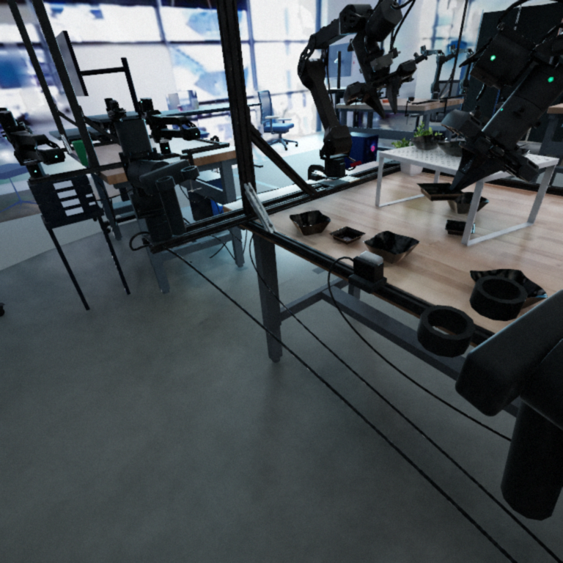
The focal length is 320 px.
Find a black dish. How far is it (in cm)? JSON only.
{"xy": [306, 221], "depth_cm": 86.2}
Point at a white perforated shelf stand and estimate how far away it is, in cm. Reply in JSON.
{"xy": [479, 187], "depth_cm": 64.9}
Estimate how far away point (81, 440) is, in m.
1.22
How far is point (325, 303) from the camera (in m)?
1.85
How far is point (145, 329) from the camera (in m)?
1.75
